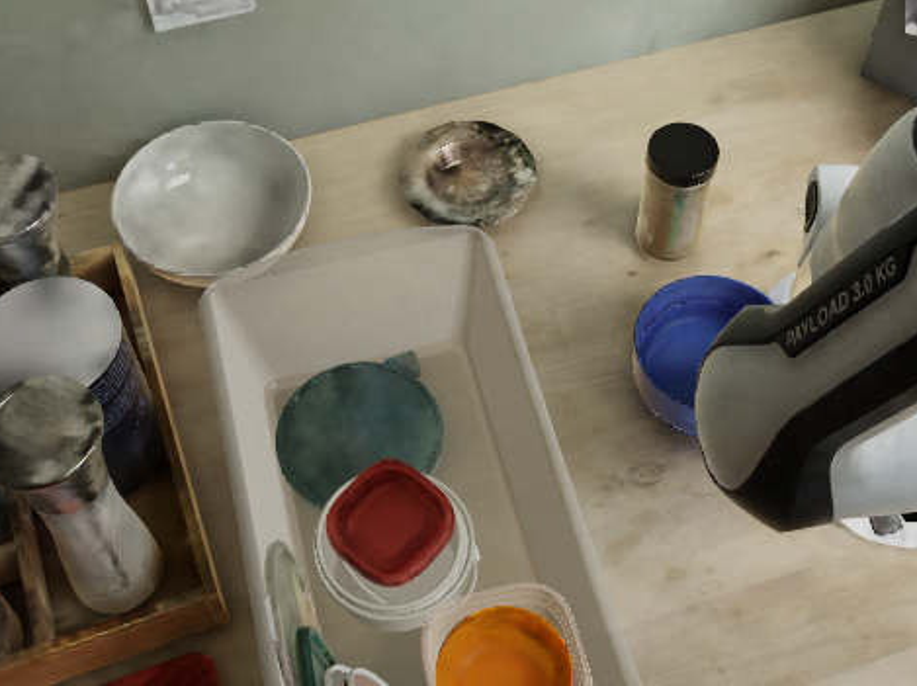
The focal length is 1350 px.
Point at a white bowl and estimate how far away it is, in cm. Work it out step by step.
Pixel: (216, 206)
Edge pixels: (119, 239), (303, 159)
Span in the image = sqrt((303 - 119)**2 + (239 - 159)**2) = 201 px
Real span ~ 14.2 cm
Depth = focal length * real span / span in the image = 1350 * 14.2 / 201 = 95.4 cm
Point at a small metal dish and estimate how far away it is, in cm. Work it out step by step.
Pixel: (454, 159)
Edge pixels: (399, 174), (535, 174)
Span in the image = 535 - 399 = 136 px
Real span ~ 10.3 cm
Depth = focal length * real span / span in the image = 1350 * 10.3 / 136 = 102.2 cm
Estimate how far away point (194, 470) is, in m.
0.895
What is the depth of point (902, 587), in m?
0.854
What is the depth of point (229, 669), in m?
0.817
